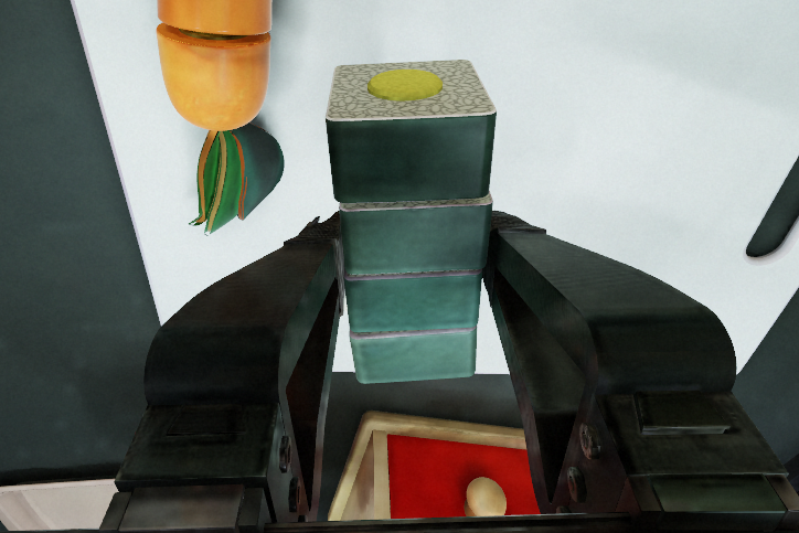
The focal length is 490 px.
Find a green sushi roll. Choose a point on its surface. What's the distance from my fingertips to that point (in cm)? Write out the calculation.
Where the fingertips would meet: pixel (410, 218), depth ≈ 14.7 cm
Green sushi roll: pixel (375, 113), depth ≈ 10.6 cm
Ahead = object depth - fingertip depth = 10.6 - 14.7 = -4.1 cm
Right of the fingertips ≈ -1.0 cm
Down from the fingertips ≈ -2.4 cm
Total distance = √(ahead² + right² + down²) = √((-4.1)² + (-1.0)² + (-2.4)²) = 4.9 cm
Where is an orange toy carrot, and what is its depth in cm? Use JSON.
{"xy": [215, 103], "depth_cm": 17.2}
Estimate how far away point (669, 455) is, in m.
0.063
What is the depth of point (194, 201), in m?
0.237
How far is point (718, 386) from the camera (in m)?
0.070
